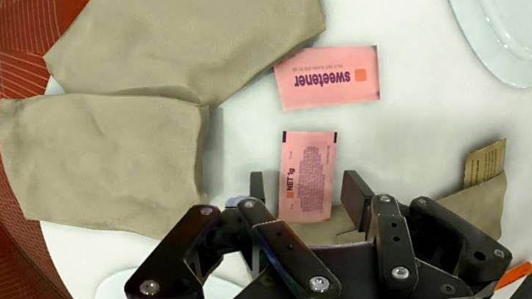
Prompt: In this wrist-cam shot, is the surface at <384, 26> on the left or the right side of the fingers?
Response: Right

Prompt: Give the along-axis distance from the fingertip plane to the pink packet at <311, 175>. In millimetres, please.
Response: Around 5 millimetres

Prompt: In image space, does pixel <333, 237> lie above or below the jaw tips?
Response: Below

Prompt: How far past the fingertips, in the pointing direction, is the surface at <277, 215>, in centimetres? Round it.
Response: Around 1 centimetre

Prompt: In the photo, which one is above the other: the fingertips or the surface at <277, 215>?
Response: The fingertips

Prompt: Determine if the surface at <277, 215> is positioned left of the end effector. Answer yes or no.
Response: Yes

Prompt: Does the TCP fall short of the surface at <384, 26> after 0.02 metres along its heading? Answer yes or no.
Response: No

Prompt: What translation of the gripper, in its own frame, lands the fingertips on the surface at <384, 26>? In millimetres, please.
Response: Right: 51 millimetres, up: 97 millimetres, forward: 9 millimetres

